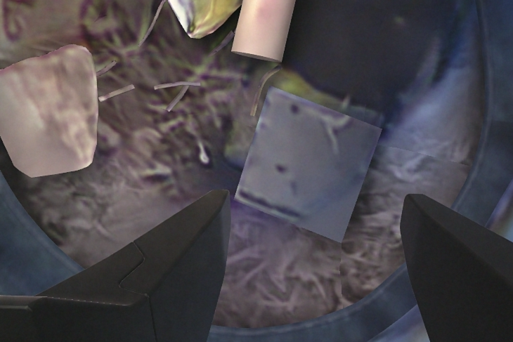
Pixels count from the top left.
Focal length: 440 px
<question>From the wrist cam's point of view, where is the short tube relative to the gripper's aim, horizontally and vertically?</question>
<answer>left: 3.2 centimeters; up: 1.0 centimeters</answer>
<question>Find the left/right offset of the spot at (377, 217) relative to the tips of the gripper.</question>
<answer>right: 7.2 centimeters</answer>
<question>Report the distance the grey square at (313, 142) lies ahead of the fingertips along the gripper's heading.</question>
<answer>22.5 centimeters</answer>
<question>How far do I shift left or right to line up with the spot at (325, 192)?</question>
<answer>right: 2.3 centimeters</answer>
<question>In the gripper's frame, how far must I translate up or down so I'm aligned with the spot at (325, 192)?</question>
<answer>down: 10.7 centimeters</answer>
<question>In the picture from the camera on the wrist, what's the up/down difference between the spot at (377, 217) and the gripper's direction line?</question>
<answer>down: 14.3 centimeters</answer>
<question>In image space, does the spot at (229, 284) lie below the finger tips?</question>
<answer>yes</answer>
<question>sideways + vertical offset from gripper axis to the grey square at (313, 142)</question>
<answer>right: 1.3 centimeters; down: 7.1 centimeters</answer>
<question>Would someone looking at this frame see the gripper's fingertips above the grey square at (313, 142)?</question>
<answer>no</answer>
